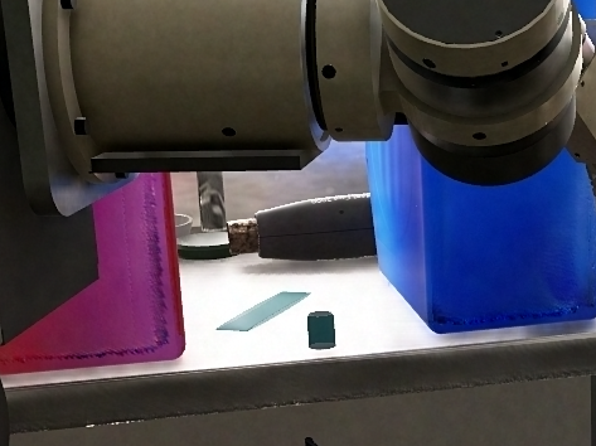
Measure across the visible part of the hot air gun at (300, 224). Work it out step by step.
Real size ≈ 6.3 cm
Opposite edges: (298, 201), (304, 260)
Size in pixels = √((304 − 298)² + (260 − 201)²) = 59 px
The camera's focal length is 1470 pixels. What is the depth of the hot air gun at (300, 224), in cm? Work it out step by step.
Depth = focal length × real size / size in pixels = 1470 × 6.3 / 59 = 157.0 cm
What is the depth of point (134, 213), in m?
1.186
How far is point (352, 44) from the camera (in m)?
0.828
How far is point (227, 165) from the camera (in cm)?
86.2
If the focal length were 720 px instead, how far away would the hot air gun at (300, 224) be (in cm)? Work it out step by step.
Depth = focal length × real size / size in pixels = 720 × 6.3 / 59 = 76.9 cm
